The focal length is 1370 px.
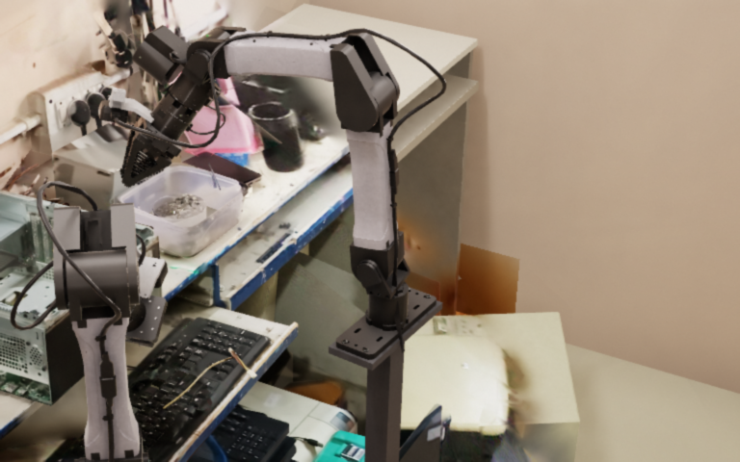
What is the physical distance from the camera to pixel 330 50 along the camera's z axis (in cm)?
190.8

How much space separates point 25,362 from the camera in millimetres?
1967

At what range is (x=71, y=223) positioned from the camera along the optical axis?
1541 mm

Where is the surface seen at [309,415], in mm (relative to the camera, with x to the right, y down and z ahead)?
(-129, 395, 2922)

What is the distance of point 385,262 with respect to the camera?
205.5 centimetres

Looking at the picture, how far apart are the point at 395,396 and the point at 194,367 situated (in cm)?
32.9

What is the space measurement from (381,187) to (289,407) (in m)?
1.053

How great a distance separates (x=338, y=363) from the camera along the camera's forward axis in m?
3.163

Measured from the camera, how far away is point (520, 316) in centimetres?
320.1

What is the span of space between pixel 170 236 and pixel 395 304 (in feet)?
1.510

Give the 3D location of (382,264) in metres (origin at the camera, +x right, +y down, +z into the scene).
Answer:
(0.018, 0.050, 2.060)

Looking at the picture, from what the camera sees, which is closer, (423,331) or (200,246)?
(200,246)

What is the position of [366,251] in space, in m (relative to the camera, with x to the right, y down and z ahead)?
(-0.005, 0.031, 2.060)

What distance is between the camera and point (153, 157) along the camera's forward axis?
2.080m

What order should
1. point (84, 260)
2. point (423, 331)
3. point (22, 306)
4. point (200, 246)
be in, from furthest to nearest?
1. point (423, 331)
2. point (200, 246)
3. point (22, 306)
4. point (84, 260)

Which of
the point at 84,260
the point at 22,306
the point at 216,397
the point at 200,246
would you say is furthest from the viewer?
the point at 200,246

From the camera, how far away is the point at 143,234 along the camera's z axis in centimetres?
210.1

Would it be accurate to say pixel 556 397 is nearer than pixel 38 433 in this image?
No

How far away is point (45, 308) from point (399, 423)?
2.025 feet

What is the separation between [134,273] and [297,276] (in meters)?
1.976

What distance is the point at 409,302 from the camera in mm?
2185

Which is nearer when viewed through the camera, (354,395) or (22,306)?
(22,306)

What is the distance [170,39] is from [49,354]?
0.506m
